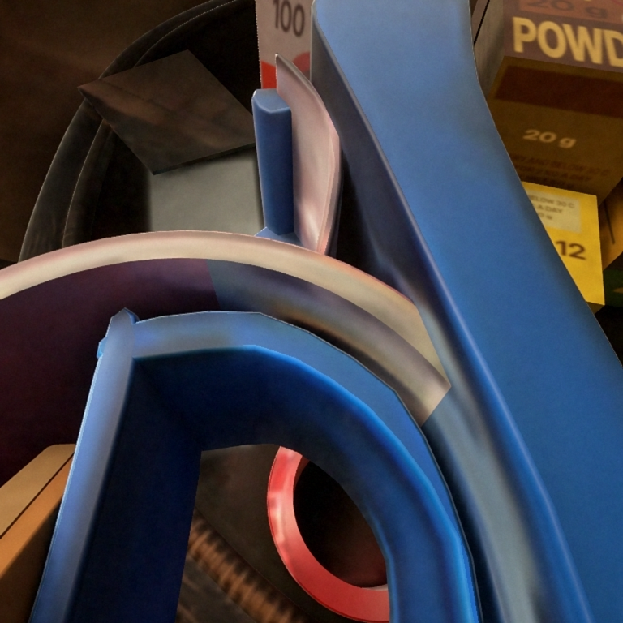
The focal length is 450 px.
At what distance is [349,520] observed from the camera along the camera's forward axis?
24.7 centimetres

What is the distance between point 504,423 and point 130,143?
0.41m

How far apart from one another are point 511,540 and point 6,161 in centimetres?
67.8

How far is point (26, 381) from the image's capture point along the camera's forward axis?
6.8 centimetres

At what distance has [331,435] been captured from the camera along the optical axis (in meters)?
0.07

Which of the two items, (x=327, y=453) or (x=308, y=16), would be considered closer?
(x=327, y=453)

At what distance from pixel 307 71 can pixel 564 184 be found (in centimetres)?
17.1

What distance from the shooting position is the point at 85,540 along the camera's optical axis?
48mm

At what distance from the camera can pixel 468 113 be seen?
0.06 meters

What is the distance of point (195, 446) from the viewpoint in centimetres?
9.2

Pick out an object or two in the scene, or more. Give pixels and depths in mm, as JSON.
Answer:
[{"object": "red tape roll", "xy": [285, 472], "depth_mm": 215}]

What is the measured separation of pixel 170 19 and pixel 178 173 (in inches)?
9.46

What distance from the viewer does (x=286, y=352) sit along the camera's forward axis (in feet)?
0.20

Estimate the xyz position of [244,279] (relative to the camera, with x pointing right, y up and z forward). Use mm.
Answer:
(-9, 4, 62)

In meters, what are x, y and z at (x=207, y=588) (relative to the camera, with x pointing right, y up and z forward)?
(-0.053, -0.141, 0.228)

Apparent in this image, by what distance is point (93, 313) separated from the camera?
0.07 metres

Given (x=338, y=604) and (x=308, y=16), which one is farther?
(x=308, y=16)

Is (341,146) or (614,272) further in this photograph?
(614,272)
